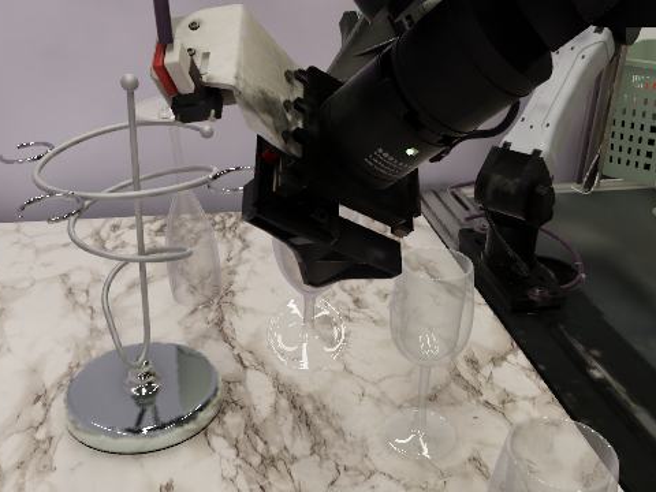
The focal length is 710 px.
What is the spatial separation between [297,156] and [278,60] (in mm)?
53

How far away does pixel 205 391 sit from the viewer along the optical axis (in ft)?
2.196

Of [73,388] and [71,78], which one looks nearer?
[73,388]

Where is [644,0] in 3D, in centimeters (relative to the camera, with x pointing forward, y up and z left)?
(26.3, 9.1, -11.8)

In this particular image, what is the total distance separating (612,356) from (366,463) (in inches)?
12.81

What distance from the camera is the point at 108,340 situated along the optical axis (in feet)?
2.552

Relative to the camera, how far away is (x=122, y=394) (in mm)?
663

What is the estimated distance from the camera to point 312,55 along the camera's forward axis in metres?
1.066

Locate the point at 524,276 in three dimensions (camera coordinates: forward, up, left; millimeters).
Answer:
(858, -37, -238)

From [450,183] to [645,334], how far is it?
0.472 meters

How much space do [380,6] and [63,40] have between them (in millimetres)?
809

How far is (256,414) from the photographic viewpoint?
2.212 ft

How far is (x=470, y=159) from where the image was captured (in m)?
1.194

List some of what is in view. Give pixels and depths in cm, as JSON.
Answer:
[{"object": "silver wine glass rack", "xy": [131, 380], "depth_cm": 67.6}, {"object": "clear wine glass", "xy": [442, 301], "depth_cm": 55.4}]

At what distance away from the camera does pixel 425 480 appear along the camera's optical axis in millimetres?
604

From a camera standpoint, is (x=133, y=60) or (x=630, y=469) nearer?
(x=630, y=469)

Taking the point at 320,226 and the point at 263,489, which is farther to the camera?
the point at 263,489

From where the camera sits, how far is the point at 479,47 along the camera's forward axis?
0.962 ft
